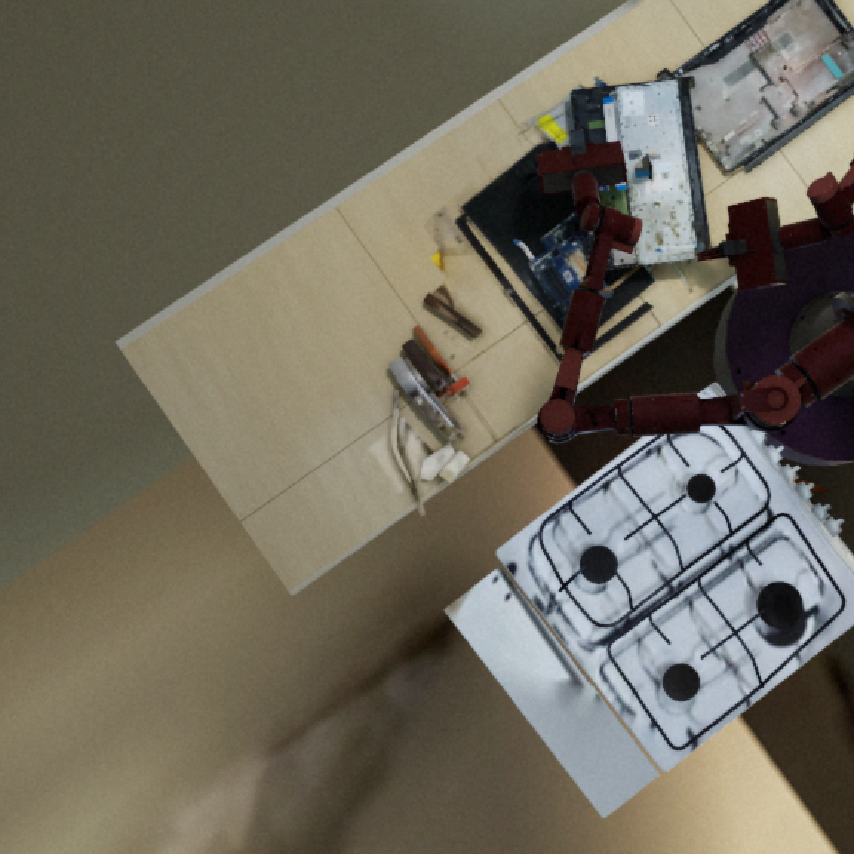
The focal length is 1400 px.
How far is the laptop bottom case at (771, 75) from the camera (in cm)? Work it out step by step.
Real size ~ 22.2 cm
Edges: (738, 29), (803, 119)
Apparent size = sqrt((803 - 738)**2 + (119 - 29)**2) = 111 px
Depth = focal length * real size / apparent size = 1400 * 22.2 / 111 = 280.0 cm
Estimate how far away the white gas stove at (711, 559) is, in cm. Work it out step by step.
Real size ~ 59.8 cm
Edges: (578, 663), (811, 483)
Apparent size = sqrt((811 - 578)**2 + (663 - 483)**2) = 294 px
Depth = focal length * real size / apparent size = 1400 * 59.8 / 294 = 284.8 cm
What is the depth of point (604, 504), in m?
2.822
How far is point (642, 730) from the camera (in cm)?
279.2
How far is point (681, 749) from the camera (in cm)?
277.7
